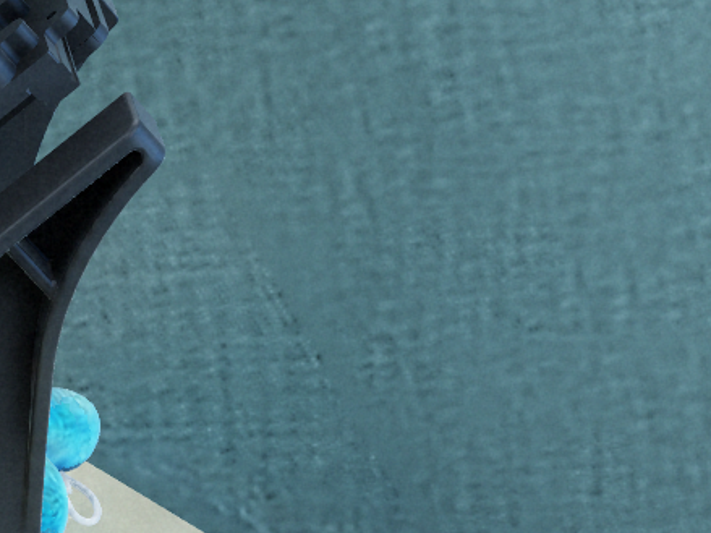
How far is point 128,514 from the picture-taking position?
909mm

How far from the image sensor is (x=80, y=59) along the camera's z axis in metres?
0.790

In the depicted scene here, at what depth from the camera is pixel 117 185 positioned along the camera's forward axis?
0.756 m

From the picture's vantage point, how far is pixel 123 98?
76.4 cm

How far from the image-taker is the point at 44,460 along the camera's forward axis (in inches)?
31.27

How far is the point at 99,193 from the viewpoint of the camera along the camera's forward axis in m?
0.763
